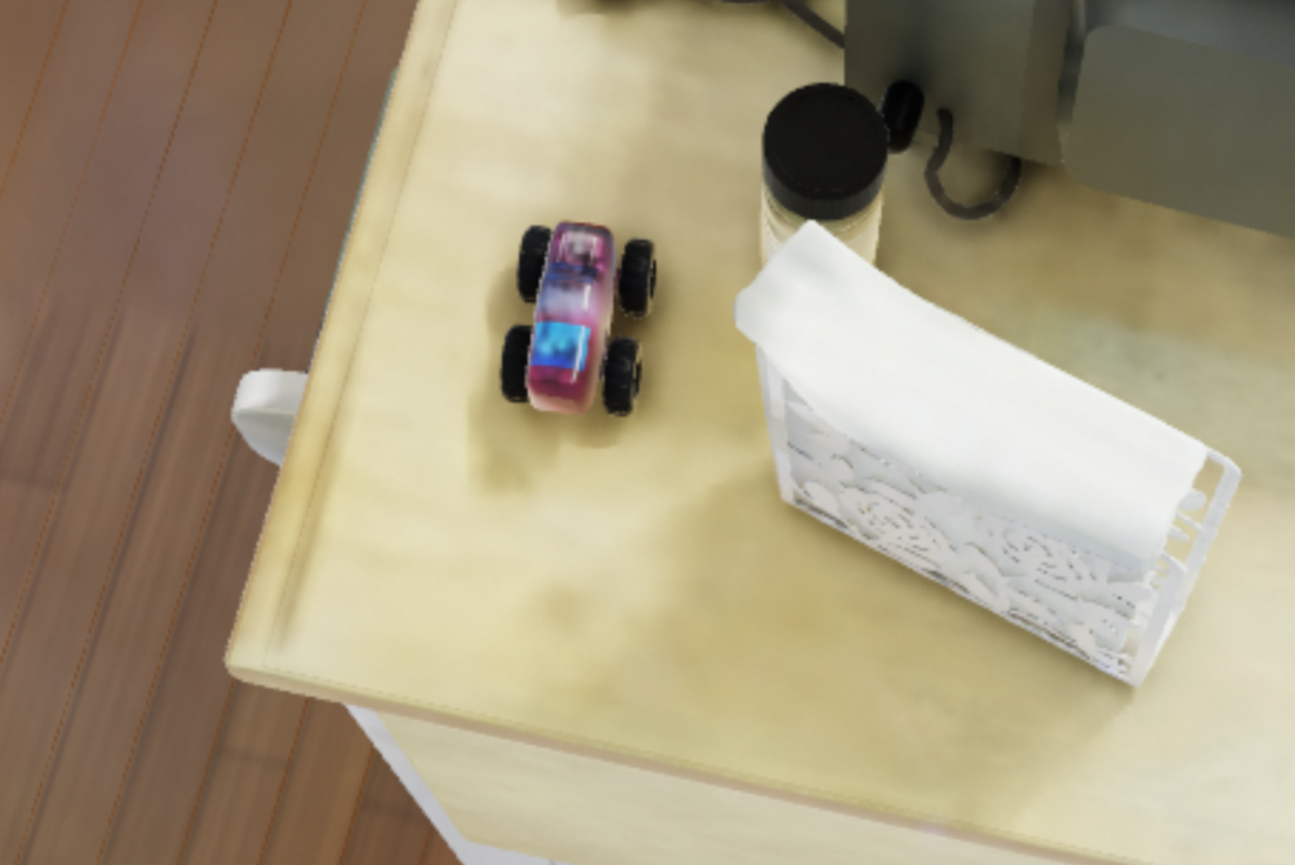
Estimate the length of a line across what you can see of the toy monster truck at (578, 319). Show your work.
True size ≈ 7.4 cm
Endpoints: (564, 413), (594, 223)
Size in pixels = √((594 − 564)² + (413 − 223)²) = 192 px
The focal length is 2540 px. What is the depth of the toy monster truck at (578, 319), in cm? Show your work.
Depth = focal length × true size ÷ size in pixels = 2540 × 7.4 ÷ 192 = 97.9 cm
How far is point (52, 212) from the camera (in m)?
1.973
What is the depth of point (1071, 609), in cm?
93.0
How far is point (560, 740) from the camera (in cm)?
96.6
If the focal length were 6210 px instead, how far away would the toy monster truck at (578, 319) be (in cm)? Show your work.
Depth = focal length × true size ÷ size in pixels = 6210 × 7.4 ÷ 192 = 239.3 cm
